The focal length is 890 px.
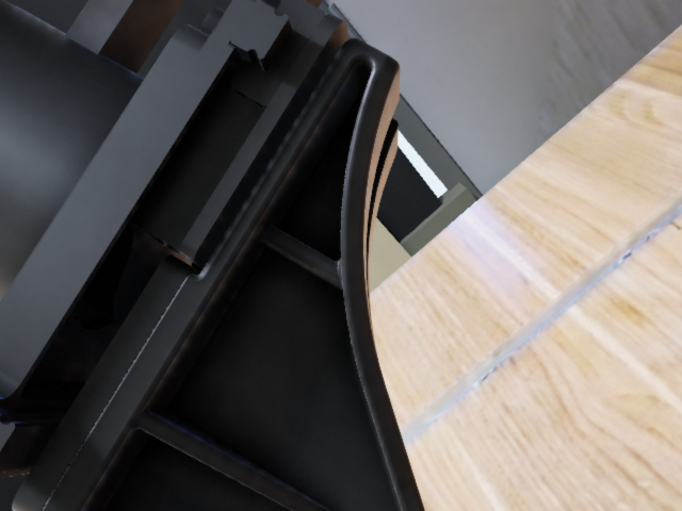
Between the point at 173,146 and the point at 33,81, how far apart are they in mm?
35

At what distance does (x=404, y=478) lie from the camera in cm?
16.0

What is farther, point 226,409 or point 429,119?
point 429,119

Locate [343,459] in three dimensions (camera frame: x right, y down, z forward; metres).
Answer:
(0.000, 0.037, 0.163)

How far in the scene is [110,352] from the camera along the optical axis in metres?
0.150

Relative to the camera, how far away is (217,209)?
0.494 feet

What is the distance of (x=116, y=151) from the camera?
148 mm

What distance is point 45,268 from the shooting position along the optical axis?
0.145 m

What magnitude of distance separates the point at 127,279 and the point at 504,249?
21.31 inches

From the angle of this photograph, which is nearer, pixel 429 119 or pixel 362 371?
pixel 362 371

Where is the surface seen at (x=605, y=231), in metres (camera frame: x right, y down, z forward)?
(0.181, -0.016, 0.609)

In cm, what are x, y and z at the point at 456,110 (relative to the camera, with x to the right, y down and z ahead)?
(26.0, -32.7, 200.9)

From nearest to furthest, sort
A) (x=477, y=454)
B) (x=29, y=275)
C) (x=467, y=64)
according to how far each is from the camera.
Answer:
(x=29, y=275) < (x=477, y=454) < (x=467, y=64)

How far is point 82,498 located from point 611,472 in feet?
1.164

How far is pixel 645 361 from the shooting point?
0.488m

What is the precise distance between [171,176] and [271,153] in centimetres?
1.8

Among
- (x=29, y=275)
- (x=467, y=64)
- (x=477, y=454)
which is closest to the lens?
(x=29, y=275)

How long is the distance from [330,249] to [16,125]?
0.199 feet

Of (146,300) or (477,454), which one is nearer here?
(146,300)

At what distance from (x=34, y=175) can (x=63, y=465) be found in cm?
5.0

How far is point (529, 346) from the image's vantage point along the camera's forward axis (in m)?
0.571

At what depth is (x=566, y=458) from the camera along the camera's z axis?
47.4cm

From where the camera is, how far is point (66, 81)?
0.544 ft
